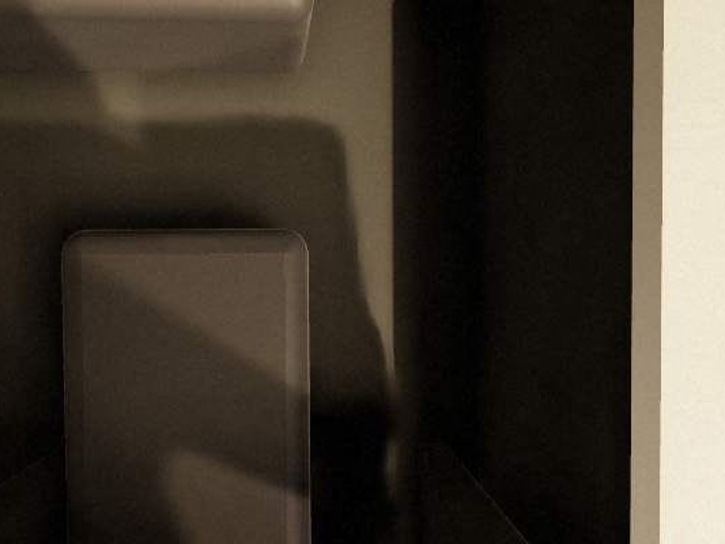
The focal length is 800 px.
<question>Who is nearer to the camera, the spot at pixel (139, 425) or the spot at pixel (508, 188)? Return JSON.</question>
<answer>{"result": "spot at pixel (139, 425)"}</answer>
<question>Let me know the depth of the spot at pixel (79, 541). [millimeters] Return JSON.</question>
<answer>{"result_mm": 96}</answer>
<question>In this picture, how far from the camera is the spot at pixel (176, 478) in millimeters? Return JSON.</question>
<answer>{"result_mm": 97}</answer>
